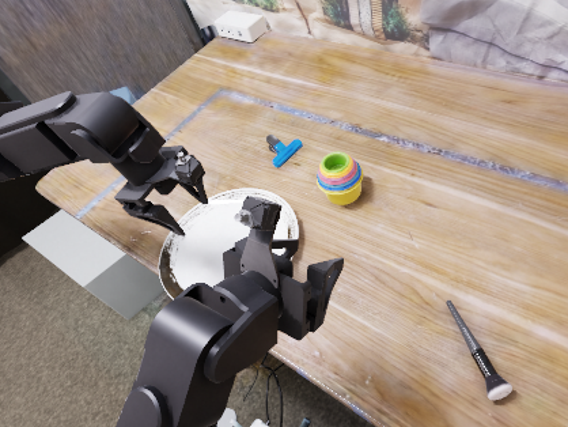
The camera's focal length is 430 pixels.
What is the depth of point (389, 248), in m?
0.709
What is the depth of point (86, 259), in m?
1.664
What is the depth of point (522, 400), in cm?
53.3
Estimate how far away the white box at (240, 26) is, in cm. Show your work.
Physical span: about 15.5 cm
Endpoints: (214, 22), (266, 31)
Span in the image = sqrt((266 - 214)^2 + (31 - 22)^2) = 53 px
Depth = focal length * physical span / span in the image = 430 * 15.5 / 53 = 125.8 cm
